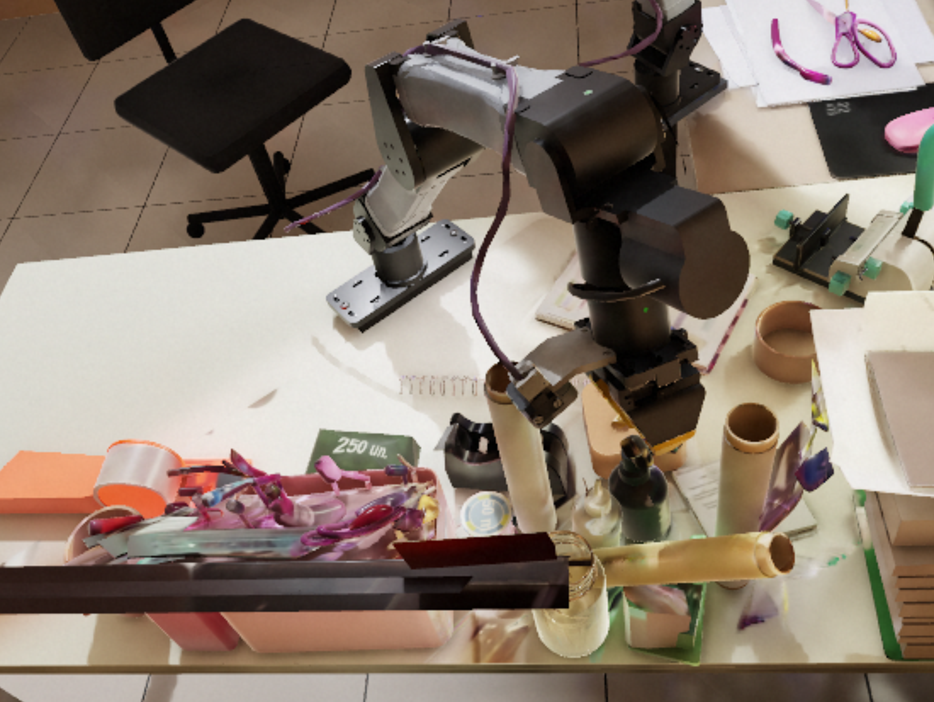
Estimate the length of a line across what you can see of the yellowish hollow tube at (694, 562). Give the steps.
Physical span ≈ 3.4 cm
Opposite edges: (692, 539), (696, 582)
Span in pixels = √((696 - 692)² + (582 - 539)²) = 43 px
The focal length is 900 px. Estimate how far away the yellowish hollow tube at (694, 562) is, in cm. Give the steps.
Distance from the camera = focal length · physical span / span in pixels = 900 · 3.4 / 43 = 71.2 cm
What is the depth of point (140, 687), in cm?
167.6
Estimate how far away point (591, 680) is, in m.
1.547
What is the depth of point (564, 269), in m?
1.122
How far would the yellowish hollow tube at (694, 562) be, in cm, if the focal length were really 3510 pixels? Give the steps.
Distance from the camera = focal length · physical span / span in pixels = 3510 · 3.4 / 43 = 277.5 cm
